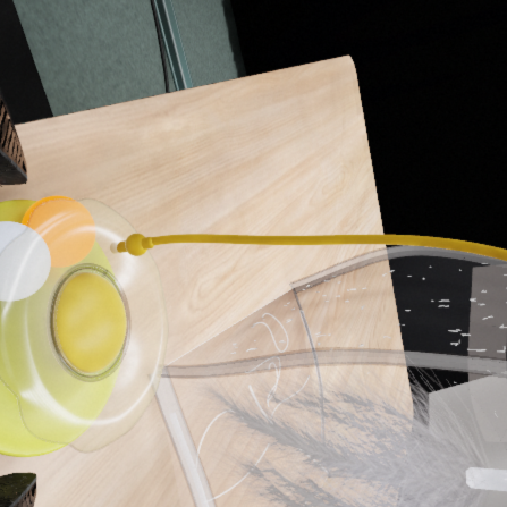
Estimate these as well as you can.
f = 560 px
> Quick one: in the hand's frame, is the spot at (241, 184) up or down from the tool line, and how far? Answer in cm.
up 10.3 centimeters
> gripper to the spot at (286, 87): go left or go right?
right
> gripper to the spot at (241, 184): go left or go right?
right
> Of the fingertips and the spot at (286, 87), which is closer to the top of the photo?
the spot at (286, 87)
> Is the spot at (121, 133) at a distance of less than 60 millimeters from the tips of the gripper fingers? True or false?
false
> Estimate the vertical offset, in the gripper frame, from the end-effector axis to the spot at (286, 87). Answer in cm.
up 22.0 centimeters
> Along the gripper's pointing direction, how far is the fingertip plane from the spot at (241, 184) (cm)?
around 22.3 centimeters
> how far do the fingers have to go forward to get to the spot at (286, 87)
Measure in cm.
around 32.8 centimeters
